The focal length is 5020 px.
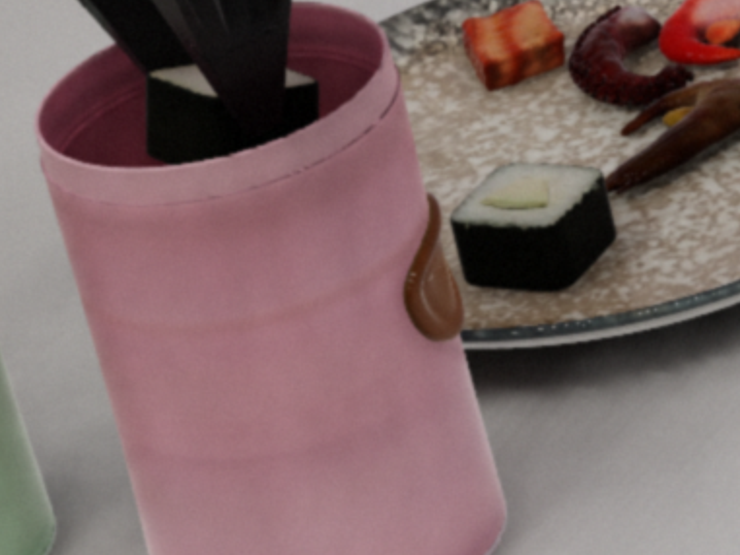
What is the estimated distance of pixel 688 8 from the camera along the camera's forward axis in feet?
5.64

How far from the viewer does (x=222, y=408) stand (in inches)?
55.74

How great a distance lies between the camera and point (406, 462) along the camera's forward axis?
4.707ft

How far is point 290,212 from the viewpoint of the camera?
1.39 meters

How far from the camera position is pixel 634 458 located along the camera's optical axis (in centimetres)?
150.3

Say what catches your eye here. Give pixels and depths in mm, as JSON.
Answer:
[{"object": "pink cup", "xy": [230, 292], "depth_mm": 1397}, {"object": "dark red curved food", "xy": [605, 35], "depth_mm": 1705}, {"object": "brown curved food", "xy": [696, 129], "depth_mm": 1636}]

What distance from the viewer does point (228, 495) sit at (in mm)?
1430

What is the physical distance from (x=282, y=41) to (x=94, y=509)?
216mm

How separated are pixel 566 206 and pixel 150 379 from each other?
0.20m

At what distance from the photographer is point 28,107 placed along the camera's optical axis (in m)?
1.83

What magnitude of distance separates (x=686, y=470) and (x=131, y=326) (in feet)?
0.60

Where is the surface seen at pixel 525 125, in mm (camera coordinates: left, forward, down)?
(-52, 1692, -51)

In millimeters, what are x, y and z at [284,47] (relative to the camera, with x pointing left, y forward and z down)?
(24, 1395, -64)

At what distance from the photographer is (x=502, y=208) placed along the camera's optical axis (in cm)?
158.6

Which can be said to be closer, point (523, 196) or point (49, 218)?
point (523, 196)

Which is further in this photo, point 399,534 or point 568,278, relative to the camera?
point 568,278

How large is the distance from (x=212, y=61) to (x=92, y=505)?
0.22 m

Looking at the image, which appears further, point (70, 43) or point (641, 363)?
point (70, 43)
